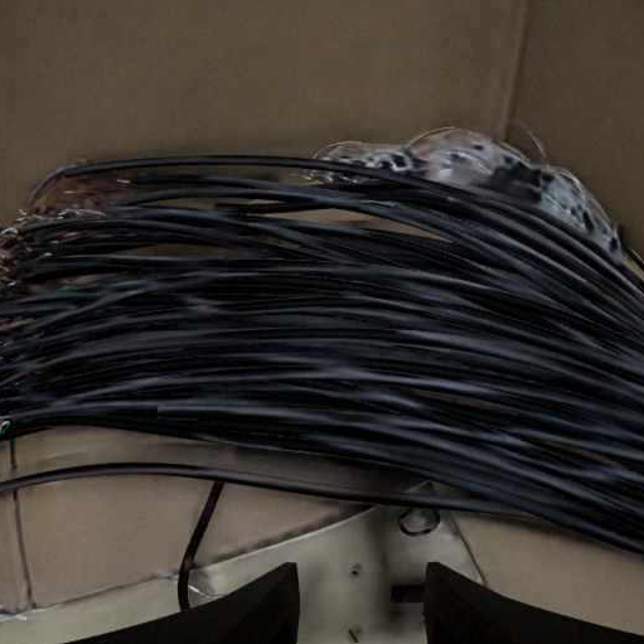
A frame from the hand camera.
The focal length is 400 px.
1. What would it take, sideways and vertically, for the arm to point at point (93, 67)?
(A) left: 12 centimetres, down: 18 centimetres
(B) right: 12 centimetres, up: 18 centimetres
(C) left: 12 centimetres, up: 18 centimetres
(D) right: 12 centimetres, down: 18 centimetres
(C)
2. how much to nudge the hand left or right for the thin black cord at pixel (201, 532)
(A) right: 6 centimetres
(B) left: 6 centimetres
(B)
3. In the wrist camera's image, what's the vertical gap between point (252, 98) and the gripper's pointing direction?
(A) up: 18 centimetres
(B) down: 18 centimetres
(A)
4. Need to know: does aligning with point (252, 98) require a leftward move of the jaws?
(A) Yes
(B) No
(A)
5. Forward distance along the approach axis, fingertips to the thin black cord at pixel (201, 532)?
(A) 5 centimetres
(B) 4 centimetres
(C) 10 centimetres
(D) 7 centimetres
(B)
